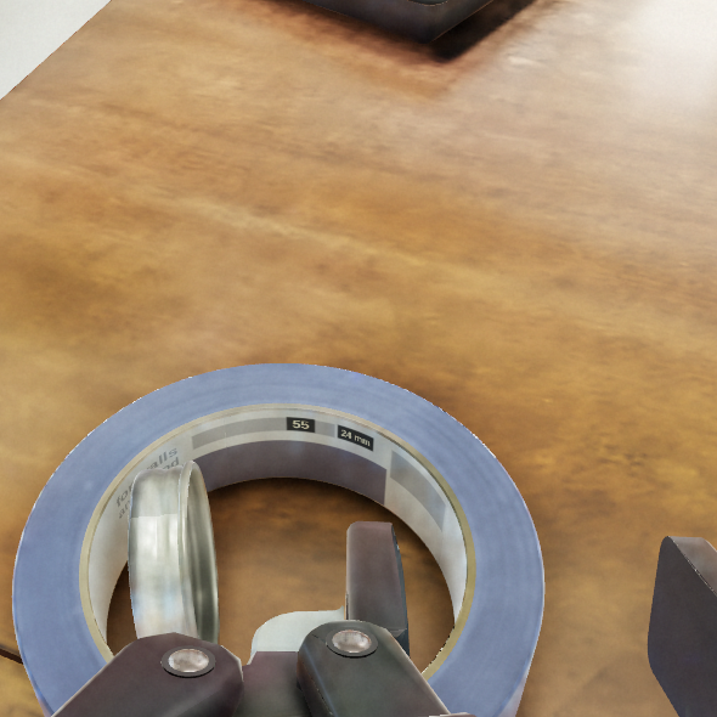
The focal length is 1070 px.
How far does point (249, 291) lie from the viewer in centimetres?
31.6

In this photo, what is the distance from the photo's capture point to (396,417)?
24.5cm

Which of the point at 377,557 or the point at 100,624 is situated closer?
the point at 377,557

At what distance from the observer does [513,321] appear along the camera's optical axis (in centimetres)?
31.0

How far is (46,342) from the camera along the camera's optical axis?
29.8 cm

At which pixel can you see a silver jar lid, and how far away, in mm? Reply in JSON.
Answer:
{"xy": [182, 582], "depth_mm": 199}

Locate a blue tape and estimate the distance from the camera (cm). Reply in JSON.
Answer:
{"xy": [73, 593], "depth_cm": 21.0}

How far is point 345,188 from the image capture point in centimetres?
35.2

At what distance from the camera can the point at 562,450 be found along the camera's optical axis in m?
0.277

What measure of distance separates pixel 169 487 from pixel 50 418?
82mm

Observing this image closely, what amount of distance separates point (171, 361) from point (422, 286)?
7.8 cm

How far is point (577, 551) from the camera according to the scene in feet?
0.837

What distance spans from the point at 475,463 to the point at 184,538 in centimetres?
7.0

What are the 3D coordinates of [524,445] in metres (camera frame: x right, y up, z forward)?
(0.042, -0.022, 0.277)

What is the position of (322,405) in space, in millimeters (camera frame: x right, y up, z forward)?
(-8, -11, 247)

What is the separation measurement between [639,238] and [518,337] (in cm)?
6.1

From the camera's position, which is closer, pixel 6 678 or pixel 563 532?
pixel 6 678

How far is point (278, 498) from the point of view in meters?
0.262
